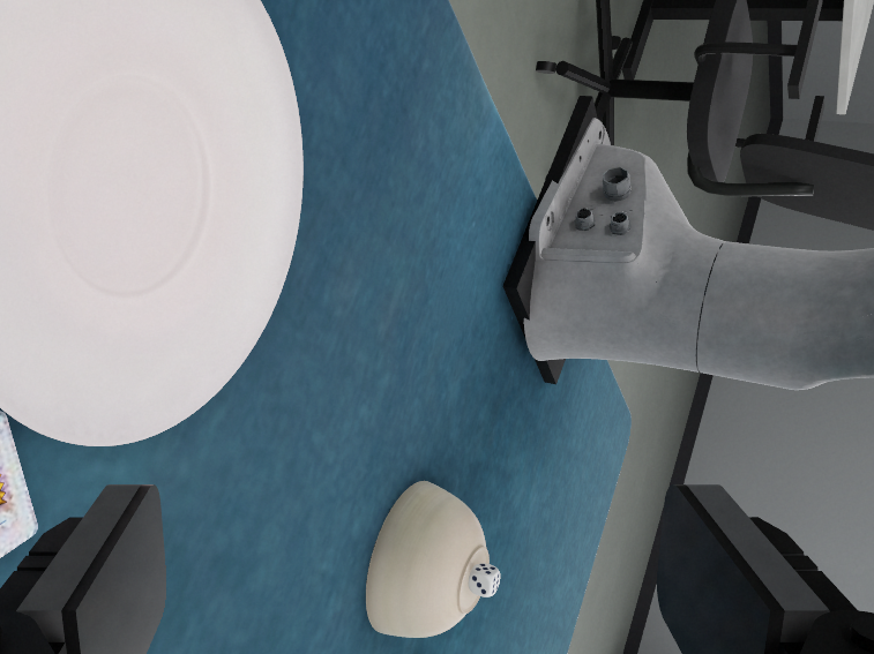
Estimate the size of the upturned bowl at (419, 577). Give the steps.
Physical span ≈ 10.5 cm
Edges: (409, 637), (448, 492)
Span in pixels = √((448 − 409)² + (637 − 492)²) = 150 px
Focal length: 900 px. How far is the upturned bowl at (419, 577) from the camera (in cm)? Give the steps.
Depth = focal length × physical span / span in pixels = 900 × 10.5 / 150 = 63.0 cm
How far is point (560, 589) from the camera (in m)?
1.07
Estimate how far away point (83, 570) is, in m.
0.11
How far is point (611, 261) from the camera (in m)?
0.72
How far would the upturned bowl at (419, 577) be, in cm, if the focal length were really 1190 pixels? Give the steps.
Depth = focal length × physical span / span in pixels = 1190 × 10.5 / 150 = 83.3 cm
